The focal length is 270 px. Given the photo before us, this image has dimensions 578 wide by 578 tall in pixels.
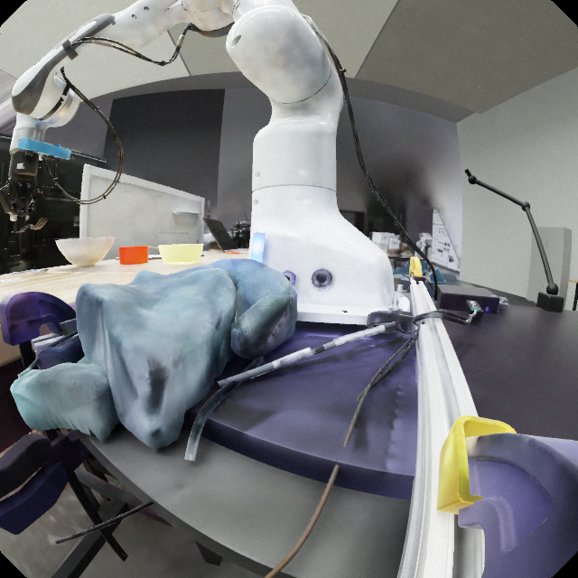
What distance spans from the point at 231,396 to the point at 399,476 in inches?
4.08

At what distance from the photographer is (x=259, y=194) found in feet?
0.994

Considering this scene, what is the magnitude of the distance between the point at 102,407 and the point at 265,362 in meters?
0.123

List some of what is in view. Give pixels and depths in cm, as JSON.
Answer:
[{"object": "white bowl", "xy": [77, 248], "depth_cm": 51.0}, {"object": "teal cloth", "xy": [172, 353], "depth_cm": 12.7}, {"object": "dark laptop", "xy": [212, 225], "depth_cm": 135.3}]

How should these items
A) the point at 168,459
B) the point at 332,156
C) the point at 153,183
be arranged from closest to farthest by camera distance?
the point at 168,459 → the point at 332,156 → the point at 153,183

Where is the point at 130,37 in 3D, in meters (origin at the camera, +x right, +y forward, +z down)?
(-0.314, 0.296, -0.498)

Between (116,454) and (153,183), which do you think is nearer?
(116,454)

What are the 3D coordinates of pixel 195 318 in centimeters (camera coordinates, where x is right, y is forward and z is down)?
(-5.5, 15.2, 1.7)

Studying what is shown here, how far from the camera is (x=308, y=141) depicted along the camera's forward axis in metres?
0.276

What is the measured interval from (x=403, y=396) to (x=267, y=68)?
0.342 m

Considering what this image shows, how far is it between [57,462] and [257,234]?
0.300 meters

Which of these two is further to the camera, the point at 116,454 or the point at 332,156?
the point at 332,156

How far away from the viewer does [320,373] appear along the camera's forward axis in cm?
18.4

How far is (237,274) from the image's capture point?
0.209 meters

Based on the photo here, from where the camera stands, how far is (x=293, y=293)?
240 mm

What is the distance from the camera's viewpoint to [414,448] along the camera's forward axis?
10.1 centimetres

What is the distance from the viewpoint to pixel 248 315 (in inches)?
7.33

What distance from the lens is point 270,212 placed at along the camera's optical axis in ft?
0.970
